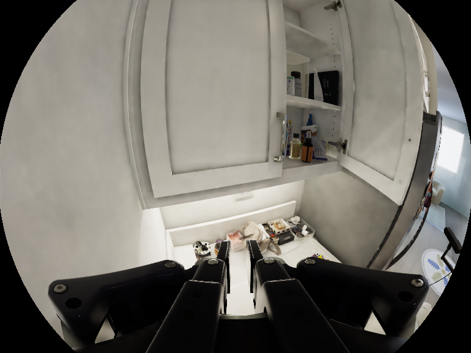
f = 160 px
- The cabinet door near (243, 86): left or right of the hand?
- Right
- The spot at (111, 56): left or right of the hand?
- Left
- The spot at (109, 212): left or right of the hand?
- Left
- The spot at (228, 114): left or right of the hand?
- Left
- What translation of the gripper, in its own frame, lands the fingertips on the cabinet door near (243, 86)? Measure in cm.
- 1.7 cm right, then 30.2 cm up, then 24.7 cm forward
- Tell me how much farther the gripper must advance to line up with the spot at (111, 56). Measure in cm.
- ~5.2 cm
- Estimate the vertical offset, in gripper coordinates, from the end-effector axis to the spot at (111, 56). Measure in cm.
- 28.1 cm up
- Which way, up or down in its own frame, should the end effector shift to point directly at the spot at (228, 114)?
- Up
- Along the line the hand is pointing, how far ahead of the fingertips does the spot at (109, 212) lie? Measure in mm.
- ~83 mm
